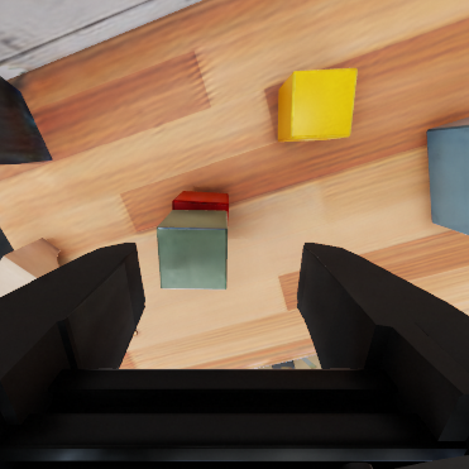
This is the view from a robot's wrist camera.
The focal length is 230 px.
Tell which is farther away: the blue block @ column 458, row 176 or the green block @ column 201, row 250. the blue block
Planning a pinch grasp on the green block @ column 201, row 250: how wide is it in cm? around 2.9 centimetres
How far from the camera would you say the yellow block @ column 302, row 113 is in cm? around 10.5 centimetres
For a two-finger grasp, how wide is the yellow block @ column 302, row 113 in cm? around 3.7 centimetres
